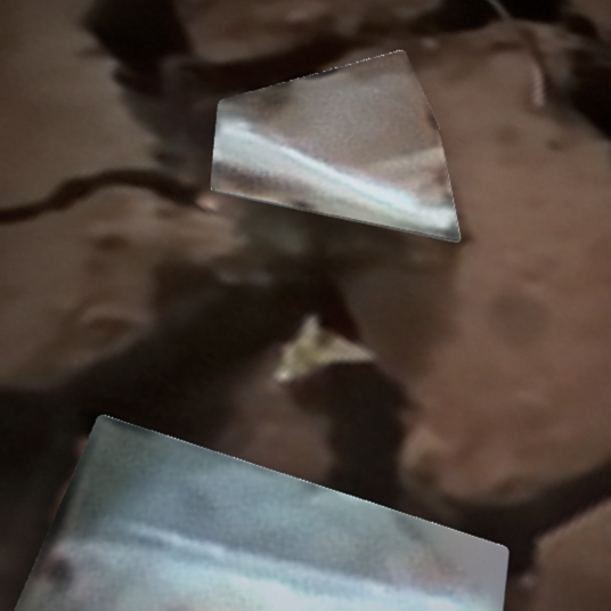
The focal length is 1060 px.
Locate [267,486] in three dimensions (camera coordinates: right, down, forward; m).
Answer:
(-0.012, 0.058, 0.342)

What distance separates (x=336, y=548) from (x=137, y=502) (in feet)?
0.215

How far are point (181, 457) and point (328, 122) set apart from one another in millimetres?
147

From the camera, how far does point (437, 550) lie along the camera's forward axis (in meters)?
0.330

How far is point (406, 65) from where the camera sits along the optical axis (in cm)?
42.8

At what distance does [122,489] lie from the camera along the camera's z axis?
0.343 metres

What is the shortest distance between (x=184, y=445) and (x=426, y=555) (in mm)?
86

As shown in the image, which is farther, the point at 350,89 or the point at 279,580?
the point at 350,89

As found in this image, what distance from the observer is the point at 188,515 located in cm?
33.8

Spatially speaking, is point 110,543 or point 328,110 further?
point 328,110

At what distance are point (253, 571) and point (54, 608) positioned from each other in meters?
0.062

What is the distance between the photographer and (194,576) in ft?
1.077

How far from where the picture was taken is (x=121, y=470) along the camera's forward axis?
346mm

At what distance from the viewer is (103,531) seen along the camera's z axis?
0.336m

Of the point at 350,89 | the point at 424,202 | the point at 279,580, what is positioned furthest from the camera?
the point at 350,89

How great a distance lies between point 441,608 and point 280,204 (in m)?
0.158

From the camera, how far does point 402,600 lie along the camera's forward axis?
0.322 meters

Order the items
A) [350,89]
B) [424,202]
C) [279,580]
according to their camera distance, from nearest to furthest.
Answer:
[279,580], [424,202], [350,89]

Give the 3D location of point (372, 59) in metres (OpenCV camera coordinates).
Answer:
(0.027, -0.100, 0.430)

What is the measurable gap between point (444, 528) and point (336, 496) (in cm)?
3.5

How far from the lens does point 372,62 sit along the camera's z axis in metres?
0.430

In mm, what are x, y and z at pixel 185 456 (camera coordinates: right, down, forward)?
(-39, 49, 348)

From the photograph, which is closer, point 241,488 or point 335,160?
point 241,488
